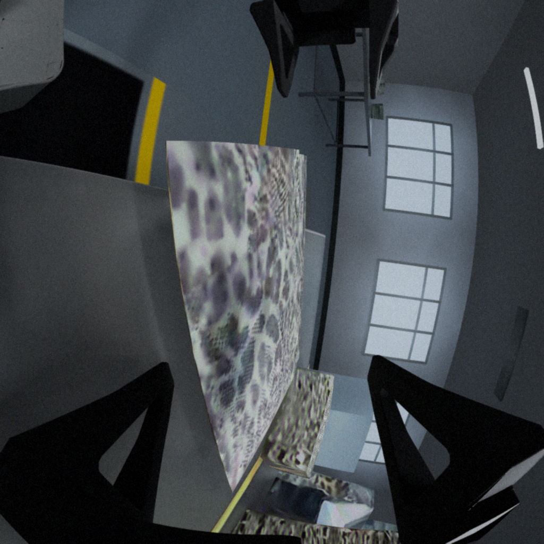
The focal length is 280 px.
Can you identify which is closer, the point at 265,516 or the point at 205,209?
the point at 205,209

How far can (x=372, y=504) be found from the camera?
1.146 ft

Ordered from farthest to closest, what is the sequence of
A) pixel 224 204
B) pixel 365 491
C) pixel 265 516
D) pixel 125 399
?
pixel 365 491 → pixel 265 516 → pixel 224 204 → pixel 125 399

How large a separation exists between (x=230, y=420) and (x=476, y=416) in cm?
11.2

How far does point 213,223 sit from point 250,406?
111mm

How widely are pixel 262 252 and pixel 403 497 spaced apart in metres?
0.123

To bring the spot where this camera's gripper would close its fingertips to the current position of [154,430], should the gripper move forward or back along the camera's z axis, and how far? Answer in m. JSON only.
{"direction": "back", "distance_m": 0.021}

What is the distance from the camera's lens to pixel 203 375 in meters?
0.098

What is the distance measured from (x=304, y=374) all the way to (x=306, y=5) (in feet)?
1.377

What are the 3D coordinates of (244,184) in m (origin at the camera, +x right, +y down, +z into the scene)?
(-0.011, -0.036, 0.109)

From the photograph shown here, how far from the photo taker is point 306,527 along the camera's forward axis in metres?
0.254

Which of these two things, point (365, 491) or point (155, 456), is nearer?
point (155, 456)

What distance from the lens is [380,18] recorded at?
0.118m

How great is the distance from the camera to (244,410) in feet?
0.467

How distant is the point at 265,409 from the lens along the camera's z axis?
0.587ft

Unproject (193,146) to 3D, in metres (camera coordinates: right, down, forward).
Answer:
(-0.024, -0.038, 0.075)

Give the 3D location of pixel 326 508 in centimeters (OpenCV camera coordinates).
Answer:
(9.7, 42.0, 36.1)

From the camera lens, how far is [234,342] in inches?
4.72

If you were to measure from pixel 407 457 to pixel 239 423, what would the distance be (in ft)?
0.300

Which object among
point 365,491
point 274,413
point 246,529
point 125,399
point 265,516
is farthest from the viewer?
point 365,491

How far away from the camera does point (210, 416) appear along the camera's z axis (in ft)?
0.350

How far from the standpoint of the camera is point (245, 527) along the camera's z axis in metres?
0.246

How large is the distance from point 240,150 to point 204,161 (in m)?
0.025

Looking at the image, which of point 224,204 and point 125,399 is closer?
point 125,399

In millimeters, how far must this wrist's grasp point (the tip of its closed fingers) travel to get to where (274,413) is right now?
115

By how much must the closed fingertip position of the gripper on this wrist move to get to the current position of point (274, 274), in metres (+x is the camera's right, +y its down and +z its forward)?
(0.003, -0.041, 0.047)

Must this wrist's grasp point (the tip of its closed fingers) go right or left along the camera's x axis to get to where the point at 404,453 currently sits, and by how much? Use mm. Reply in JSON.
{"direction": "right", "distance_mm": 50}
